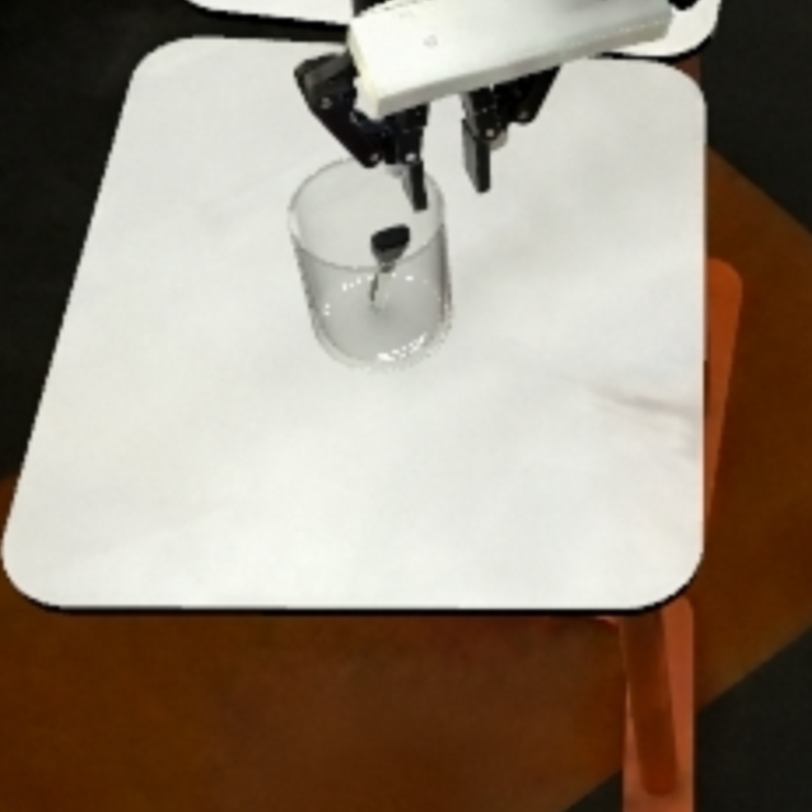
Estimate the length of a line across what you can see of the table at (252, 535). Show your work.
Real span ≈ 35.8 cm
Edge pixels: (3, 533), (702, 539)
Span in pixels = √((702 − 3)² + (539 − 533)²) = 699 px
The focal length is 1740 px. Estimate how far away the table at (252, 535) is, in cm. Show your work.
Distance from the camera = focal length × real span / span in pixels = 1740 × 35.8 / 699 = 89.1 cm
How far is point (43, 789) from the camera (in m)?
1.492
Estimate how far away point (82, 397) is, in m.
0.942
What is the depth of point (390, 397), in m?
0.944
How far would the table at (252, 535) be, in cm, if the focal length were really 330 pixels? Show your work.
Distance from the camera = focal length × real span / span in pixels = 330 × 35.8 / 699 = 16.9 cm
